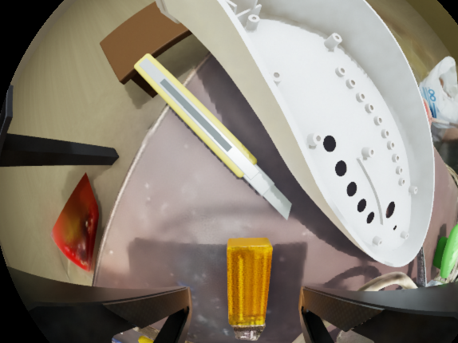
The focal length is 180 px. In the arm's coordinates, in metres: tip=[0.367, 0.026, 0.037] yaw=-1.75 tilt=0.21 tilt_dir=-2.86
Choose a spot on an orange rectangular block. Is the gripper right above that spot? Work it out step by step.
Orange rectangular block: pixel (243, 251)
Going straight down, the gripper lands at: (244, 285)
Offset right in the image ≈ 0.000 m
Offset up in the image ≈ 0.022 m
Image right, in the arm's axes = (cos(yaw), sin(yaw)) = (cos(-1.75), sin(-1.75)) = (-0.178, -0.984)
Image up, in the arm's axes = (-sin(yaw), cos(yaw)) = (0.984, -0.178)
Move = offset right × image right + offset up × image up = 0.000 × (-0.178, -0.984) + 0.022 × (0.984, -0.178) = (0.022, -0.004) m
Target = tip + move = (0.367, 0.026) + (0.022, -0.004) = (0.389, 0.022) m
Distance to move = √(0.022² + (-0.004)²) = 0.022 m
Lined up (within 0.02 m)? 0.022 ≥ 0.02, so no
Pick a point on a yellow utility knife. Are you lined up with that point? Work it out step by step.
Yellow utility knife: pixel (239, 160)
Going straight down, the gripper lands at: (244, 285)
Offset right in the image ≈ -0.001 m
Offset up in the image ≈ 0.068 m
Image right, in the arm's axes = (cos(yaw), sin(yaw)) = (cos(-1.75), sin(-1.75)) = (-0.178, -0.984)
Image up, in the arm's axes = (-sin(yaw), cos(yaw)) = (0.984, -0.178)
Move = offset right × image right + offset up × image up = -0.001 × (-0.178, -0.984) + 0.068 × (0.984, -0.178) = (0.067, -0.011) m
Target = tip + move = (0.367, 0.026) + (0.067, -0.011) = (0.434, 0.015) m
Distance to move = √(0.067² + (-0.011)²) = 0.068 m
Lined up (within 0.02 m)? 0.068 ≥ 0.02, so no
